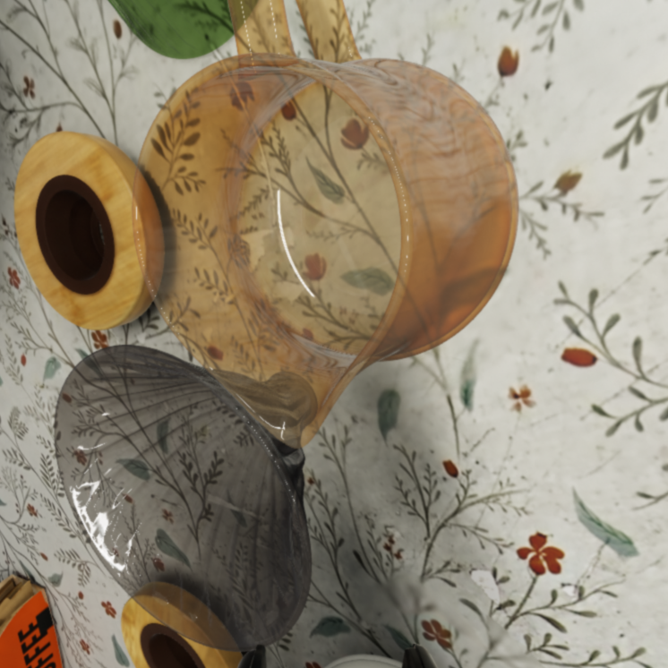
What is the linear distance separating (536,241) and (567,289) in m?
0.020

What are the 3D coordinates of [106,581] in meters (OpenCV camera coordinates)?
(-0.186, 0.200, 0.351)

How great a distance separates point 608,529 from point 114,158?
0.848 feet

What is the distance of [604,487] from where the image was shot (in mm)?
166

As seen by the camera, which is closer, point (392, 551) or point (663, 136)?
point (663, 136)

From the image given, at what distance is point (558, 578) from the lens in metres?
0.185

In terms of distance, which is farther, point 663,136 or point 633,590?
point 633,590

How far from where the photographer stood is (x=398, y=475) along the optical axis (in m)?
0.203

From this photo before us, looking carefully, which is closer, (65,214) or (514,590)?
(514,590)

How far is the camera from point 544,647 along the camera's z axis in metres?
0.197

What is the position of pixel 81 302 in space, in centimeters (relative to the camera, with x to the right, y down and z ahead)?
(-13.6, -1.8, 22.2)

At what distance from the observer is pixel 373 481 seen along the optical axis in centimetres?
21.0

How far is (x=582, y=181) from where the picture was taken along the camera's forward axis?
0.461ft

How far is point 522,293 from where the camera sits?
0.519 feet

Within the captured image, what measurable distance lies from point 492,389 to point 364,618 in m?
0.153

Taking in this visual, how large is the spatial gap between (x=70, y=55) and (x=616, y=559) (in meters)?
0.345

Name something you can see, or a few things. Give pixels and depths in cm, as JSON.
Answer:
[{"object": "orange coffee box", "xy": [15, 664], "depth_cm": 38.3}, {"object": "grey glass dripper", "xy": [227, 511], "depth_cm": 18.4}, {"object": "orange glass pitcher", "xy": [340, 221], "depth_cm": 17.5}]

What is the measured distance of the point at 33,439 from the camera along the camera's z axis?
340mm
